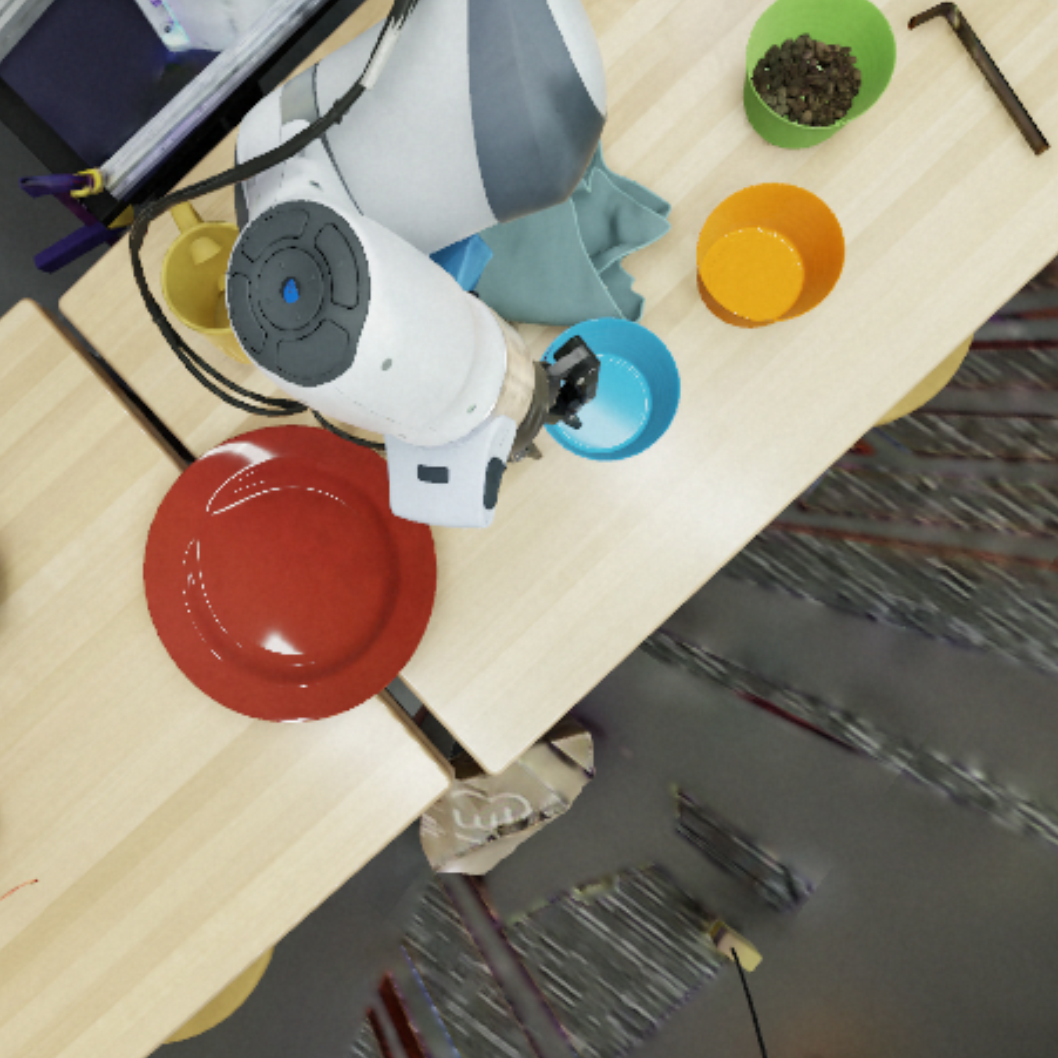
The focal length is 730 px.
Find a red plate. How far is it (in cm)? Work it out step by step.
Location: (320, 566)
Opposite edges: (206, 451), (370, 696)
Size in pixels = √((370 − 206)² + (696 − 451)²) = 295 px
True size ≈ 26.0 cm
Depth = focal length × true size / size in pixels = 730 × 26.0 / 295 = 64.3 cm
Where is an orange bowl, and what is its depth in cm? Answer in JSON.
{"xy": [751, 277], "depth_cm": 64.5}
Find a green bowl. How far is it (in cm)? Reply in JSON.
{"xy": [822, 5], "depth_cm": 61.4}
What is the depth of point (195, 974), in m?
0.66
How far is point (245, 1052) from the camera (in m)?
1.60
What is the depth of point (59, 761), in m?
0.67
